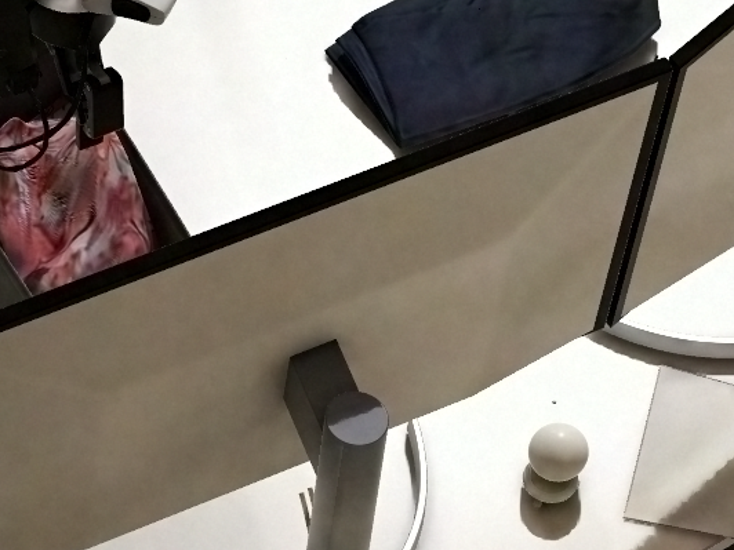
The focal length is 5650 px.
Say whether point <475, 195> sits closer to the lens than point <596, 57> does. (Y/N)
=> Y
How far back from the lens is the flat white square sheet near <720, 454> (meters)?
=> 4.6 m
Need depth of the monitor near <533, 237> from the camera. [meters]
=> 4.2 m
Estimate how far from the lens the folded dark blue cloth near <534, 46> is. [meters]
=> 4.8 m
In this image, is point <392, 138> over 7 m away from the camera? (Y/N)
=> N
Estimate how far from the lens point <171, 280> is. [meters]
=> 4.0 m
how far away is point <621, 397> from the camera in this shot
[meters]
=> 4.7 m
